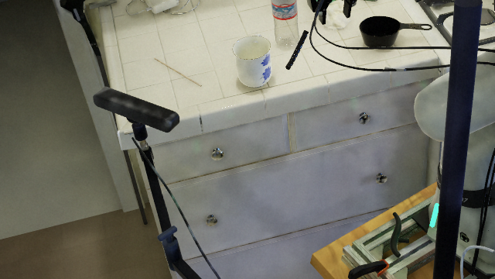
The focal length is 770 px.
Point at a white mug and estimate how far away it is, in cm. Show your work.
Position in the image: (255, 63)
Edges: (249, 36), (259, 87)
Size in pixels = sqrt((259 - 249)^2 + (87 - 36)^2) = 52 px
True size ≈ 12.3 cm
Depth = focal length * true size / size in pixels = 770 * 12.3 / 52 = 182.1 cm
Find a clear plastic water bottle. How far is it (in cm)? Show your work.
Position in the image: (285, 9)
Edges: (274, 24), (297, 23)
Size in pixels = sqrt((297 - 274)^2 + (24 - 23)^2) = 23 px
True size ≈ 5.7 cm
Depth = focal length * true size / size in pixels = 770 * 5.7 / 23 = 190.8 cm
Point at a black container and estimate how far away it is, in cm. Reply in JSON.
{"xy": [373, 26], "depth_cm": 193.1}
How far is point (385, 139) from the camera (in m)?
2.007
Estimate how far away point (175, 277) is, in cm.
218.9
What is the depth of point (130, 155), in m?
2.670
